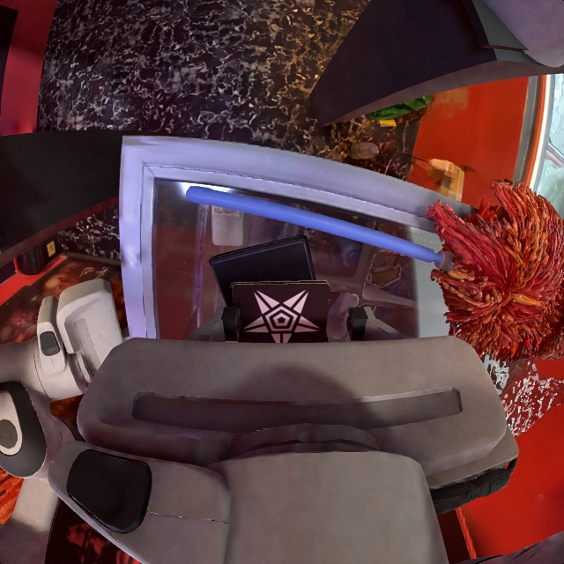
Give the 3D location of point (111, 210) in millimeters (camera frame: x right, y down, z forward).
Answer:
(-824, -347, 1120)

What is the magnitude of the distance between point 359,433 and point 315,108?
108.4 cm

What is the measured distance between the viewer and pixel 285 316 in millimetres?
193

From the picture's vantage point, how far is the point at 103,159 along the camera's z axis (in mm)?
385

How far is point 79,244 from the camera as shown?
46.96 inches

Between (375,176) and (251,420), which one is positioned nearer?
(251,420)

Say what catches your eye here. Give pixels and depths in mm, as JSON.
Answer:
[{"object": "small brownish cylinder", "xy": [364, 147], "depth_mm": 961}]

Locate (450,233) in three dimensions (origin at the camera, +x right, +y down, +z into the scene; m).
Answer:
(0.105, -0.030, 0.147)

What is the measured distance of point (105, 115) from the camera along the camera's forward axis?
0.904 metres

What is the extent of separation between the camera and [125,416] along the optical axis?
0.089 m

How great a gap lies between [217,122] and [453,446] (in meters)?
1.188

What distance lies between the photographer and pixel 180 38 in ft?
2.533

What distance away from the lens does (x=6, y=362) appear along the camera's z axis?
0.644 feet

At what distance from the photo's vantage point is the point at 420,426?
0.087 m

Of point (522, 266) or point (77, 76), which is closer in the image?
point (522, 266)

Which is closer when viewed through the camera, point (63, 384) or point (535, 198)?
point (535, 198)

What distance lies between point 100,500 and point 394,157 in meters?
1.276

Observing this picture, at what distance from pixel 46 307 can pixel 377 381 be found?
0.330 meters
